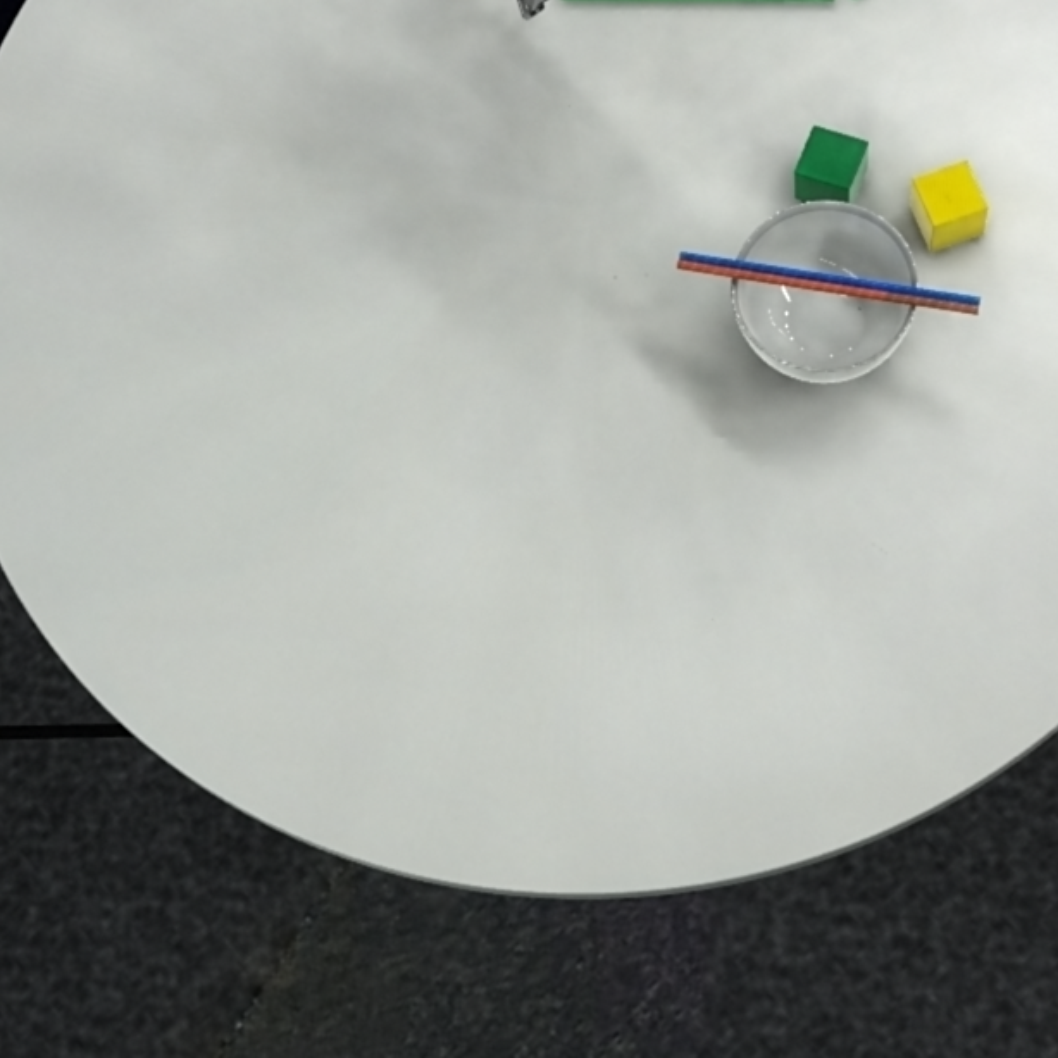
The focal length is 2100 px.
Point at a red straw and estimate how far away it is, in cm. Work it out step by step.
Location: (712, 267)
Edges: (677, 264), (978, 310)
Apparent size = sqrt((978 - 677)^2 + (310 - 264)^2) = 304 px
True size ≈ 24.5 cm
Distance = focal length * true size / apparent size = 2100 * 24.5 / 304 = 169.2 cm
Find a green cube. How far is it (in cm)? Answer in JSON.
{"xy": [829, 152], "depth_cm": 179.0}
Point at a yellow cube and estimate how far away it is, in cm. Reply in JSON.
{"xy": [941, 192], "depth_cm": 176.2}
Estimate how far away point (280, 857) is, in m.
2.441
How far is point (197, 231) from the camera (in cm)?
190.4
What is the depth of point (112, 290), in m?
1.894
